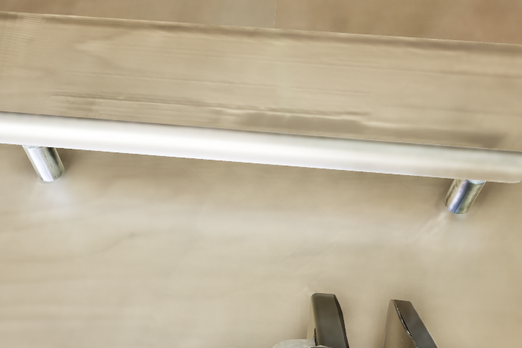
Which direction and how far sideways to align the fingertips with point x=275, y=41 (centimeters)? Number only. Positive means right.
=> -2.5
What about point x=31, y=97, within 7 cm of the jaw tips?
=> No
What lateral correction lines the TCP up with point x=199, y=4 (centimeters)? Number only. Count right as positive.
=> -9.9
How far ahead of your fingertips is point x=199, y=4, counting only the way the gripper faces (centimeters)? Number only.
=> 38.9
Forward gap along the tool axis between gripper tips and point x=275, y=41 (centimeters)? Number only.
=> 11.3
For the tool to point directly at point x=199, y=4, does it move up or down in the camera picture?
=> up
